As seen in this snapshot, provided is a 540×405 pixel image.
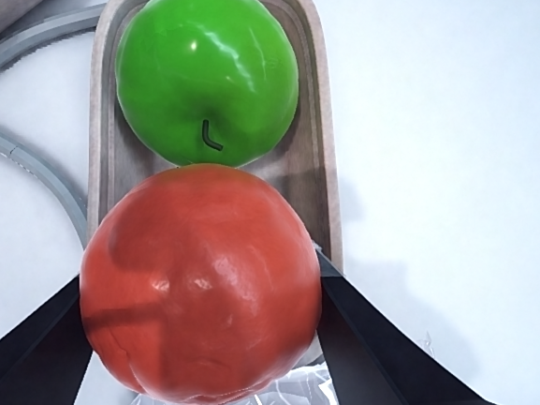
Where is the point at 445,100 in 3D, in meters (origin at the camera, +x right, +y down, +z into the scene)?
(0.109, -0.065, 0.191)

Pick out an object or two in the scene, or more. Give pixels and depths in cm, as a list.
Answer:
- orange red persimmon (168, 316): 6.6 cm
- green shiny fruit (208, 80): 10.0 cm

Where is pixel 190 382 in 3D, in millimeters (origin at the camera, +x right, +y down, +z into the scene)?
(-19, 42, 71)

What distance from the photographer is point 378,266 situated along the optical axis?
7.20 inches

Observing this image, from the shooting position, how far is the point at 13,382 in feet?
0.209

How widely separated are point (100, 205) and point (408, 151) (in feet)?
0.572

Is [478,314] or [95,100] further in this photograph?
[478,314]

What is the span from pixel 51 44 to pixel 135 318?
0.194 metres

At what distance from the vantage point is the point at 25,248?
0.164 metres

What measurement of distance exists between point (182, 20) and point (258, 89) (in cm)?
3.5

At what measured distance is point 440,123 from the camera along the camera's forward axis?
0.625 feet

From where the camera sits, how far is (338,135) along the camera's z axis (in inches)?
7.25

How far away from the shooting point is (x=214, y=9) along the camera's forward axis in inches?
3.82

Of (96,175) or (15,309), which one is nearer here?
(96,175)

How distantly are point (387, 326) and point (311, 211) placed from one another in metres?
0.074

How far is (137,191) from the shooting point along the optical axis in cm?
8.2

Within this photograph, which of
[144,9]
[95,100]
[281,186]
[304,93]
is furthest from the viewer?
[281,186]

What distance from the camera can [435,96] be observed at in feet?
0.626
